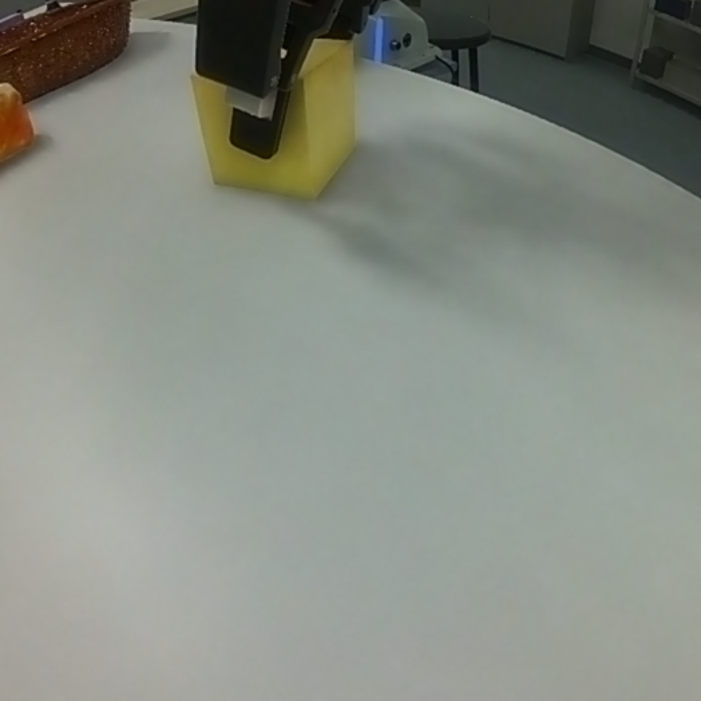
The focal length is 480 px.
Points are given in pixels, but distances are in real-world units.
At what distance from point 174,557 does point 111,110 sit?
0.35 metres

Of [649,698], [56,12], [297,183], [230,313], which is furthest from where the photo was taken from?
[56,12]

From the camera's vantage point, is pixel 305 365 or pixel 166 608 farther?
pixel 305 365

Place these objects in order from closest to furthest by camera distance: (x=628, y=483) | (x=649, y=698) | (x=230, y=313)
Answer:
1. (x=649, y=698)
2. (x=628, y=483)
3. (x=230, y=313)

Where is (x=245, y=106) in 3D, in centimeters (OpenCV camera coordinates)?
(-3.8, -9.0, 15.7)

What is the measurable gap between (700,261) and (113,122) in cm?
39.3

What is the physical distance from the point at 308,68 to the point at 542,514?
187 mm

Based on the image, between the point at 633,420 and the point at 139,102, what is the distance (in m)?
0.39

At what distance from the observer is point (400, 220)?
0.686 ft

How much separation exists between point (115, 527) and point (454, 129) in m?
0.27

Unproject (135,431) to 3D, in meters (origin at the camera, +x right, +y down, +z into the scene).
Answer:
(-0.070, 0.028, 0.145)

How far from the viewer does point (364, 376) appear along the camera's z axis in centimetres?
15.8

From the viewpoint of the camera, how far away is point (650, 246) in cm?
19.8

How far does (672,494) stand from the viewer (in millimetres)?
126

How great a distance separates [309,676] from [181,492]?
6.5 centimetres

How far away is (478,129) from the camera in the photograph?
267 mm

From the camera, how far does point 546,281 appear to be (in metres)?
0.18

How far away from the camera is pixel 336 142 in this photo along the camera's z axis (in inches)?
8.79

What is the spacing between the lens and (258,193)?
22.6 centimetres

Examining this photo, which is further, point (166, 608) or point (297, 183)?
point (297, 183)

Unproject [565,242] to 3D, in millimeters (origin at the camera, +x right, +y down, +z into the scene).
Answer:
(99, -47, 199)

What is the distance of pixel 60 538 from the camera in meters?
0.12

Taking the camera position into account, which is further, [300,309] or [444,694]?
[300,309]
